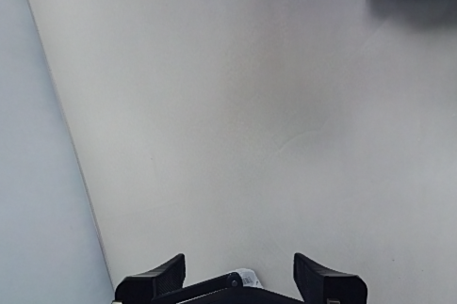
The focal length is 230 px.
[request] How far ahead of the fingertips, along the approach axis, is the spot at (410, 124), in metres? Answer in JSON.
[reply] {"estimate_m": 0.080}
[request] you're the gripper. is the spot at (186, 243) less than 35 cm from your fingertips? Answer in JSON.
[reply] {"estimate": true}
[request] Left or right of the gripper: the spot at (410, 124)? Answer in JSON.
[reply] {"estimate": "right"}
